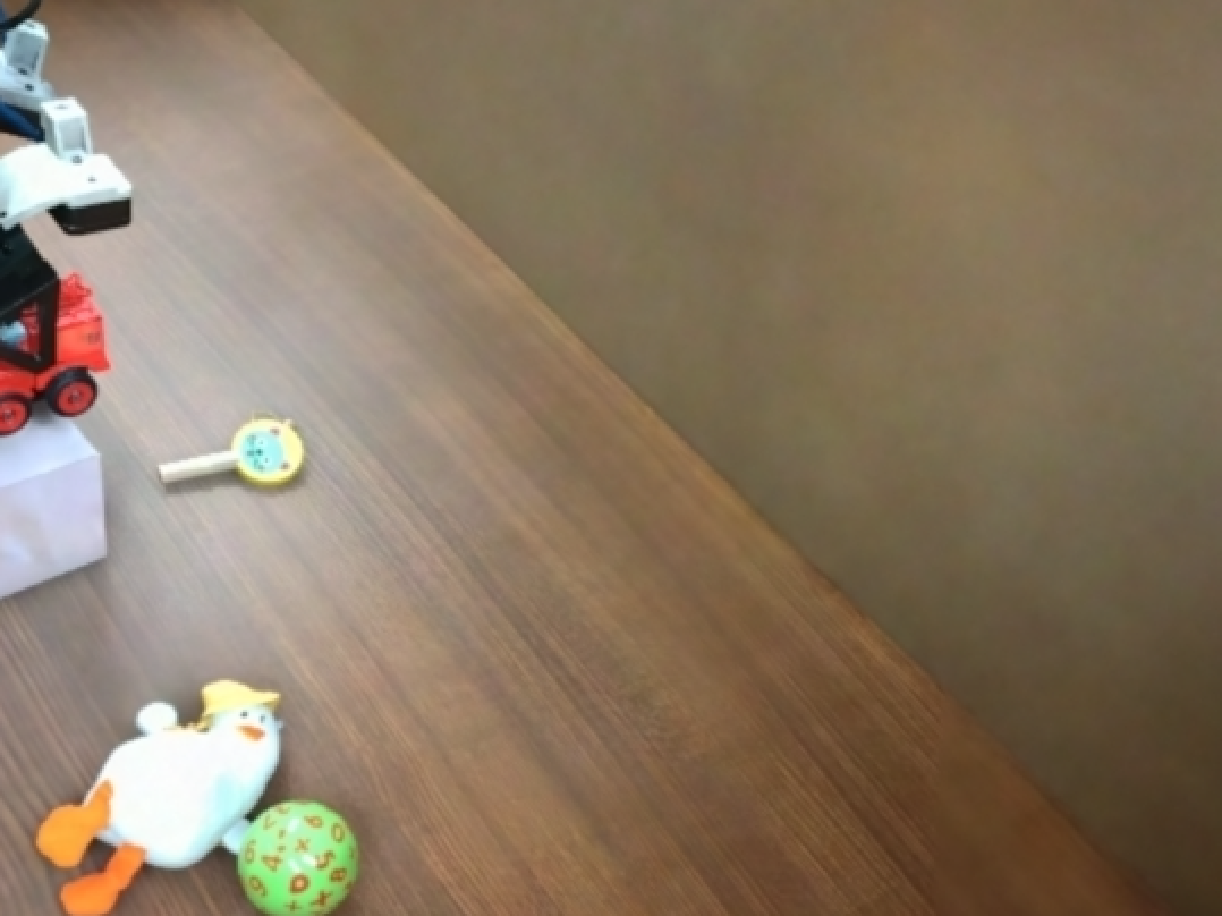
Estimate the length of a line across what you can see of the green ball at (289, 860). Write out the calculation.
Real size ~ 6.5 cm
Edge pixels: (238, 860), (357, 860)
Apparent size = 357 - 238 = 119 px
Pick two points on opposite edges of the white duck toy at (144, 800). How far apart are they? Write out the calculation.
Real size ~ 14.8 cm
Edge pixels: (38, 849), (278, 741)
Apparent size = sqrt((278 - 38)**2 + (849 - 741)**2) = 263 px
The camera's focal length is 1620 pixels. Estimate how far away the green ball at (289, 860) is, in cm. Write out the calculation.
Distance = focal length * real size / apparent size = 1620 * 6.5 / 119 = 88.5 cm
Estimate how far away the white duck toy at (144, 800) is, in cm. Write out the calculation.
Distance = focal length * real size / apparent size = 1620 * 14.8 / 263 = 91.2 cm
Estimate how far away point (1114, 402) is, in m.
0.935
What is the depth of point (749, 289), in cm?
115.6
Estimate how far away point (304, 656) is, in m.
1.055
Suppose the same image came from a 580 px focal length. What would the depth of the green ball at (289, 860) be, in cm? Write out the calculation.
Distance = focal length * real size / apparent size = 580 * 6.5 / 119 = 31.7 cm
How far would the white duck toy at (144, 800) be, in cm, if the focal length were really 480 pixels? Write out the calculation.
Distance = focal length * real size / apparent size = 480 * 14.8 / 263 = 27.0 cm
